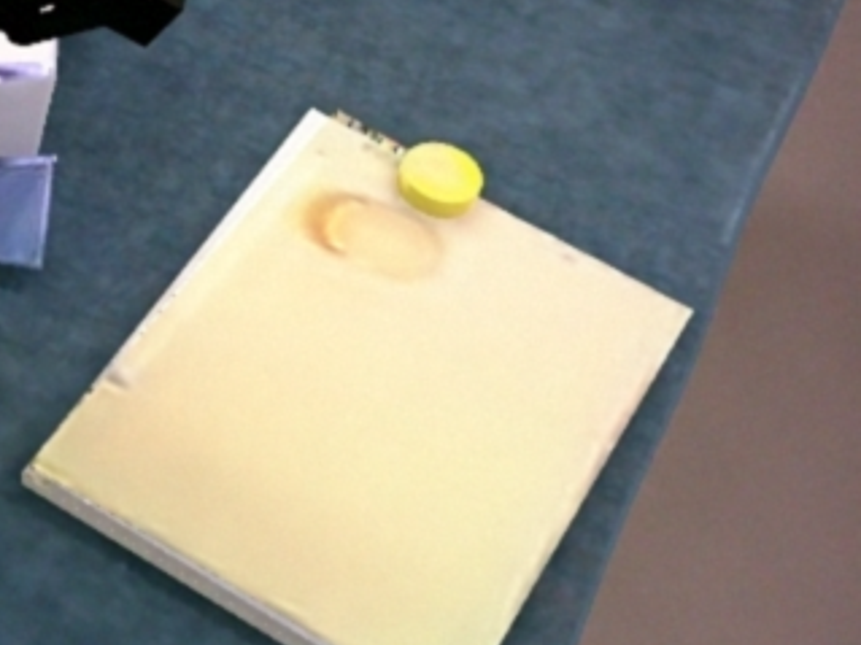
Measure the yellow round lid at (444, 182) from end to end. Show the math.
Actual span ≈ 4.3 cm
Edges: (402, 162), (477, 199)
Span in the image = √((477 − 402)² + (199 − 162)²) = 84 px
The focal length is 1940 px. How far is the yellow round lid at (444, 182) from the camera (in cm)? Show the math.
Depth = focal length × actual span / span in the image = 1940 × 4.3 / 84 = 99.3 cm
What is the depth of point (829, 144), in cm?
220.4
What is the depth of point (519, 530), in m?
0.89
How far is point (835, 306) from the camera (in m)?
2.05
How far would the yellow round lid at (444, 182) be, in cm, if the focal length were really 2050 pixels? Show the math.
Depth = focal length × actual span / span in the image = 2050 × 4.3 / 84 = 104.9 cm
